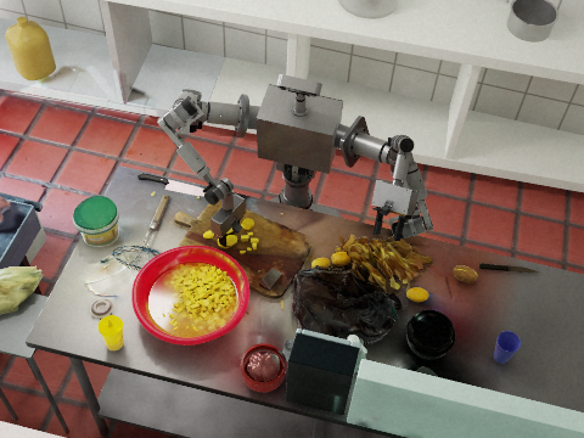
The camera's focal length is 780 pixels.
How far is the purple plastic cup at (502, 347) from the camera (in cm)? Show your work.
Real size ≈ 11.2 cm
Opposite edges: (494, 356), (516, 334)
Size in pixels = √((516 − 494)² + (356 − 334)²) = 31 px
Depth = focal length × real size / size in pixels = 780 × 11.2 / 31 = 281.8 cm
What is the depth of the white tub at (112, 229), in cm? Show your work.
Real size ≈ 13.8 cm
Opposite edges: (81, 235), (117, 225)
Size in pixels = √((117 − 81)² + (235 − 225)²) = 37 px
Depth = focal length × real size / size in pixels = 780 × 13.8 / 37 = 290.9 cm
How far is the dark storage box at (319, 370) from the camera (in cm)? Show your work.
Real size ≈ 20.0 cm
Opposite edges: (288, 363), (352, 379)
Size in pixels = √((352 − 288)² + (379 − 363)²) = 66 px
Depth = focal length × real size / size in pixels = 780 × 20.0 / 66 = 236.4 cm
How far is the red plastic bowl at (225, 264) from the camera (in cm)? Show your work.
Real size ≈ 39.8 cm
Opposite edges: (131, 295), (249, 295)
Size in pixels = 249 − 131 = 118 px
Depth = focal length × real size / size in pixels = 780 × 39.8 / 118 = 263.1 cm
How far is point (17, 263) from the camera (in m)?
3.302
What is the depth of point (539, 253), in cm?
415.2
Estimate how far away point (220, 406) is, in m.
3.216
